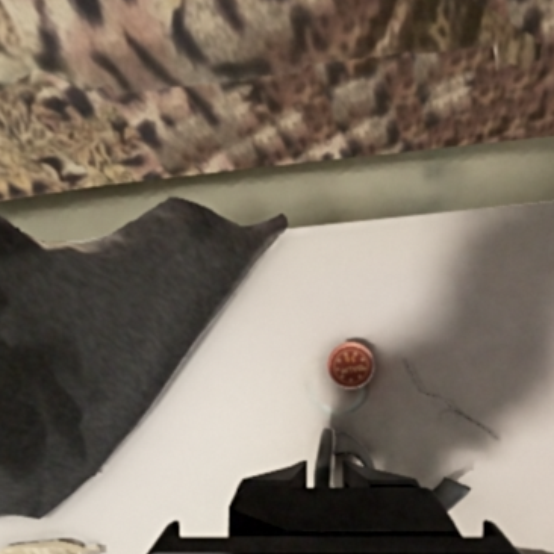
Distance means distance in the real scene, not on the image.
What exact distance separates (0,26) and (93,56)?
16.6 cm

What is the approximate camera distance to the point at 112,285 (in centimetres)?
21.4

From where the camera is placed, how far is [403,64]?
62.4 centimetres

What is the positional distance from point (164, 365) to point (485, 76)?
28.99 inches

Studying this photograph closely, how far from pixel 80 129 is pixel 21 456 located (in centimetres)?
66.9

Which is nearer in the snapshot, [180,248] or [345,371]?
[345,371]

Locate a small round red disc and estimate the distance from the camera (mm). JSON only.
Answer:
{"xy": [354, 362], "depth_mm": 173}

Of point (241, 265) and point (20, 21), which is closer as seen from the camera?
point (241, 265)

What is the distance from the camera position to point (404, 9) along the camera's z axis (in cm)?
62.9

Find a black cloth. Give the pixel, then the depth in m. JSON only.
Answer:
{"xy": [17, 351], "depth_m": 0.208}

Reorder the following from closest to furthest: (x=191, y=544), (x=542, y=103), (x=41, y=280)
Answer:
(x=191, y=544) → (x=41, y=280) → (x=542, y=103)

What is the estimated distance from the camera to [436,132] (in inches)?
23.80

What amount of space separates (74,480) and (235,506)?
0.183 m

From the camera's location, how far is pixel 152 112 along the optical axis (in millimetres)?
702

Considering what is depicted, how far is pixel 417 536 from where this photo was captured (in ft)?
0.207

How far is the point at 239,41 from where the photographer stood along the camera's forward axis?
0.684m

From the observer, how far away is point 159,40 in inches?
27.90

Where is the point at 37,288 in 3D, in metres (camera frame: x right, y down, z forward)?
(-0.147, 0.017, 0.221)

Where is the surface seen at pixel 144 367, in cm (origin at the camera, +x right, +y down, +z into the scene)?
(-8.3, 6.7, 20.4)
